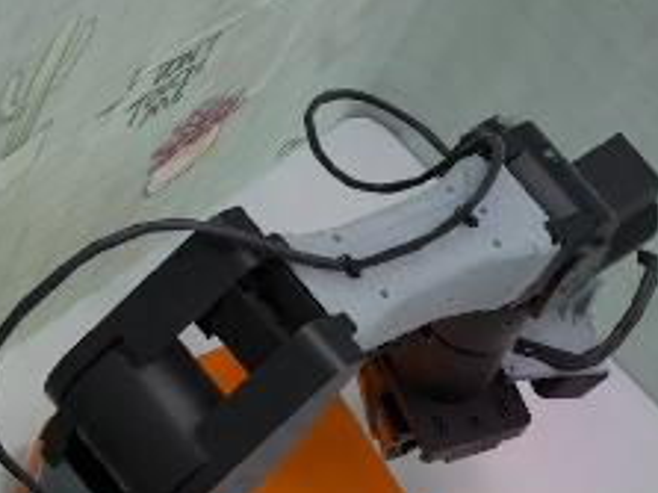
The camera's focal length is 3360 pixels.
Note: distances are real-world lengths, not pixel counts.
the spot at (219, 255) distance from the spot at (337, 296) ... 0.06 m
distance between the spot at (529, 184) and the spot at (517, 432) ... 0.20 m
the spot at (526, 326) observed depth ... 1.79 m
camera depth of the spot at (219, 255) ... 1.46 m
